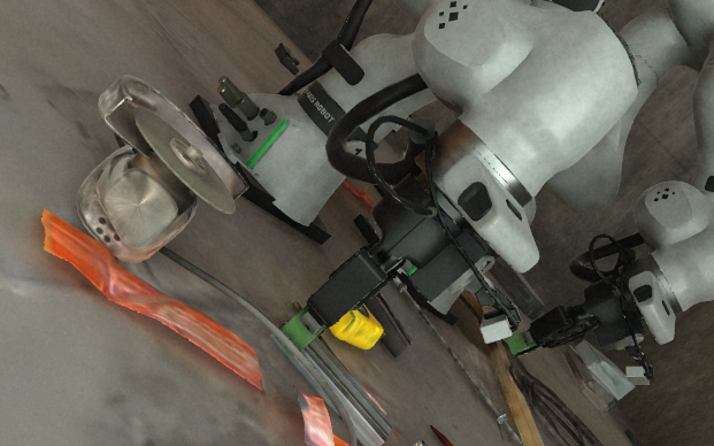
Q: What depth would a depth sensor at the camera report for the grey grinder cord at pixel x=335, y=400, in cm?
A: 51.3 cm
Q: How far is the spot at pixel x=190, y=320 from me, looking through this camera, in cm?
A: 47.7 cm
Q: Estimate depth: the coiled black cable at pixel x=575, y=420. (in cm)
A: 150.3 cm
Q: Does the spot at pixel x=336, y=440 appear closer to the camera than the threaded rod at pixel x=509, y=429 in this picture?
A: yes
Q: Say how much deeper the long light wooden batten at pixel x=522, y=408 sits than the dark grey angle grinder at pixel x=125, y=194. (in cm)
A: 68.6 cm
Q: distance from the grey grinder cord at pixel x=335, y=400 to the orange band at pixel x=321, y=417, in cm?
A: 2.7 cm
